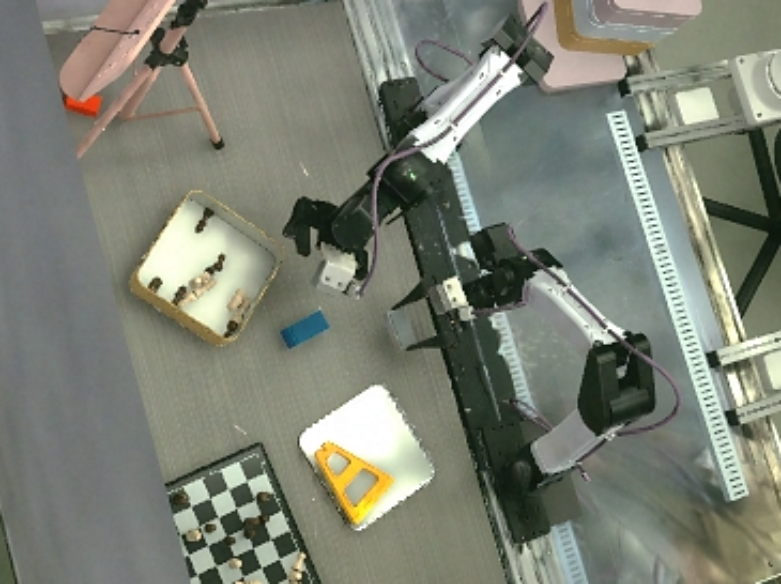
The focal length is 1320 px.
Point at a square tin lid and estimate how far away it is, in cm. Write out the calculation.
Position in the image: (377, 441)
Endpoints: (336, 408), (399, 504)
Apparent span = √((399 - 336)² + (504 - 408)²) = 115 px
True span ≈ 18.3 cm
Depth = focal length × true span / apparent span = 1320 × 18.3 / 115 = 210.1 cm
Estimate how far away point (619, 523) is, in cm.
225.8
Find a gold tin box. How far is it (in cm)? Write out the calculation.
Position in the image: (238, 242)
Endpoints: (156, 235), (258, 302)
Apparent span = √((258 - 156)² + (302 - 235)²) = 122 px
True span ≈ 19.4 cm
Depth = focal length × true span / apparent span = 1320 × 19.4 / 122 = 209.9 cm
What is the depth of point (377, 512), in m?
2.098
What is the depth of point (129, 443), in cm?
113.2
